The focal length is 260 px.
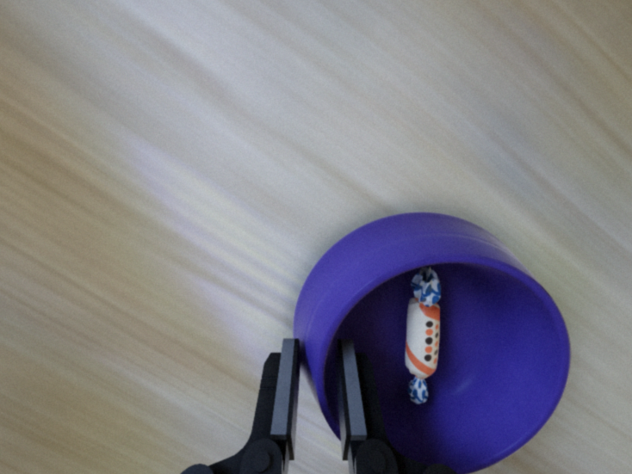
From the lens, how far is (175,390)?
151 mm

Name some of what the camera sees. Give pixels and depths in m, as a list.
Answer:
- candy (425, 311): 0.116 m

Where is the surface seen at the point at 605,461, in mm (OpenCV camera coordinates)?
(178, 138, 162)

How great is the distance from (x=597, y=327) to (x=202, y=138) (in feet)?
0.755

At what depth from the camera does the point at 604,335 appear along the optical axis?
145mm

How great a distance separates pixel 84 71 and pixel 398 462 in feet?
0.648

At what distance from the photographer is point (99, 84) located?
0.393 feet

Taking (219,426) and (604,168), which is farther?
(219,426)

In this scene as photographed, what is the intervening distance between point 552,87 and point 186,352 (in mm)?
225

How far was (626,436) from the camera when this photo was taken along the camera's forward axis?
0.519ft

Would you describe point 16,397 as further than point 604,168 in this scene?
Yes

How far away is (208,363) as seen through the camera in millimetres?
148

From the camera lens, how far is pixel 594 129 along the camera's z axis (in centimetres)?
12.4

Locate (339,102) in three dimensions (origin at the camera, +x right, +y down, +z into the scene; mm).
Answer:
(11, -62, 121)

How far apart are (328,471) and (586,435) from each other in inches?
6.18

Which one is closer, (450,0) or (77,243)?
(450,0)

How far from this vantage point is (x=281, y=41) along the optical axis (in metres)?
0.117

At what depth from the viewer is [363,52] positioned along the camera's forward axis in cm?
11.7
